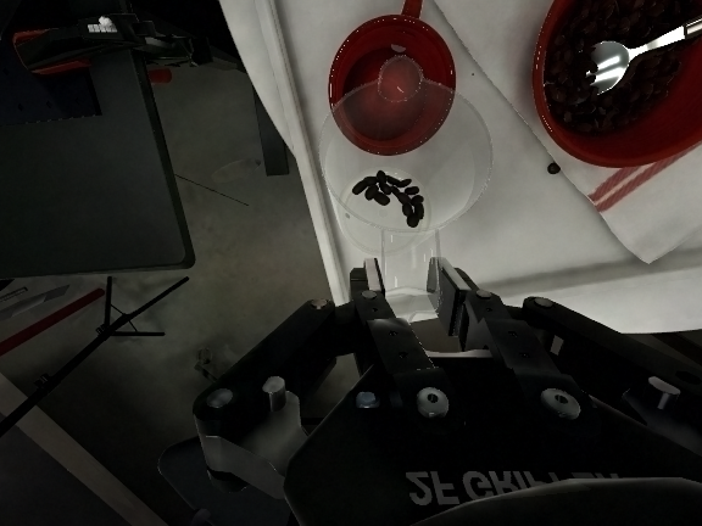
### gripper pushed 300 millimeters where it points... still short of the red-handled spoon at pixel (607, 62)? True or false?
false

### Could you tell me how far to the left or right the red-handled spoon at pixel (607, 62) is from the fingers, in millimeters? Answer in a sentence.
The lateral offset of the red-handled spoon at pixel (607, 62) from the gripper fingertips is 189 millimeters to the right.

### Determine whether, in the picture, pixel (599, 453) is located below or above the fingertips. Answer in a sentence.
In the picture, pixel (599, 453) is below the fingertips.

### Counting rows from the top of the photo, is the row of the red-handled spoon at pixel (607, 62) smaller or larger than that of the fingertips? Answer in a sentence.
The row number is smaller for the red-handled spoon at pixel (607, 62).

